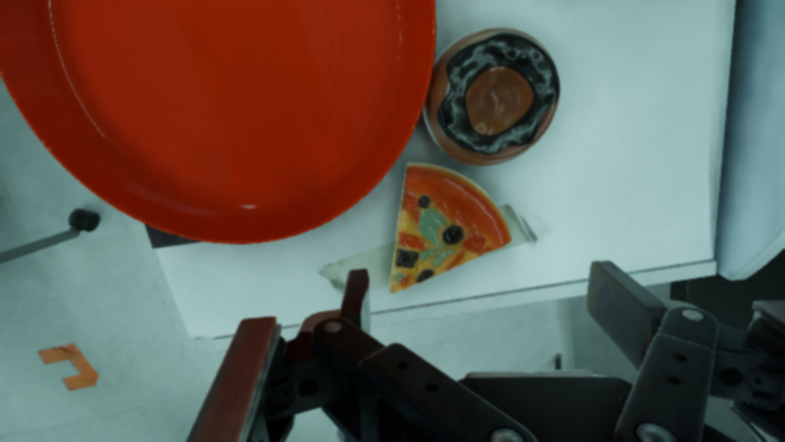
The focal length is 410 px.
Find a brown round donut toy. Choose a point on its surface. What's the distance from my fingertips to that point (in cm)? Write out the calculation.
Where the fingertips would meet: pixel (472, 273), depth ≈ 17.0 cm
Brown round donut toy: pixel (477, 104), depth ≈ 17.4 cm
Forward = object depth − fingertip depth = 17.4 − 17.0 = 0.4 cm
Right of the fingertips ≈ 0.3 cm
Down from the fingertips ≈ -7.2 cm
Distance = √(forward² + right² + down²) = √(0.4² + 0.3² + (-7.2)²) = 7.2 cm
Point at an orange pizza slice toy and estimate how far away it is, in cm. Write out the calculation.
Location: (445, 217)
Edge pixels: (397, 226), (510, 242)
Size in pixels = √((510 − 397)² + (242 − 226)²) = 114 px
Actual size ≈ 5.6 cm
Distance = focal length × actual size ÷ size in pixels = 410 × 5.6 ÷ 114 = 20.1 cm
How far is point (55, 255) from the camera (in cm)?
110.1
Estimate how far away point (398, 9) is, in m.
0.179
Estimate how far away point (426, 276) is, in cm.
20.7
